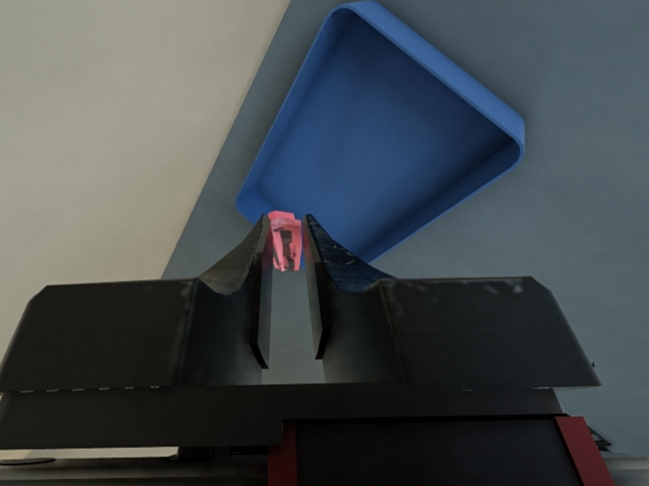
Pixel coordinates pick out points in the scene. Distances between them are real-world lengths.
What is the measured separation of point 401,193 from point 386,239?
0.042 metres

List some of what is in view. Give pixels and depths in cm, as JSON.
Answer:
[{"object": "pink utility knife", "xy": [284, 227], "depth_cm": 14.3}]

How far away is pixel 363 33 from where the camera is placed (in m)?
0.189

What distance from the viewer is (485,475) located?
0.032 m

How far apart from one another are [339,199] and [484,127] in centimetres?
12.1

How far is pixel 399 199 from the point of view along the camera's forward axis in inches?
10.01

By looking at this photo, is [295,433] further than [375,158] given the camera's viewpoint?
No

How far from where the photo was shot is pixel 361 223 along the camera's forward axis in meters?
0.286

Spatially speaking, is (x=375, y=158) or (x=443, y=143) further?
(x=375, y=158)

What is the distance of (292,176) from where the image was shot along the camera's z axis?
0.286 metres

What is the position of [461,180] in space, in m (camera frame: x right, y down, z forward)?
(0.092, -0.045, 0.222)

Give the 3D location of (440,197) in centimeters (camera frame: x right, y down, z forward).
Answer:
(8.1, -3.5, 23.3)

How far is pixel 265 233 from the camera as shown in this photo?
4.55 inches

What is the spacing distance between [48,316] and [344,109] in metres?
0.228

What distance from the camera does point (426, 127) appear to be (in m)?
0.212

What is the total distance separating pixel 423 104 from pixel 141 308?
214mm

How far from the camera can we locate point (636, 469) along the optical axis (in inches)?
1.54

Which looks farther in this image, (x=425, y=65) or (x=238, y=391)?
(x=425, y=65)
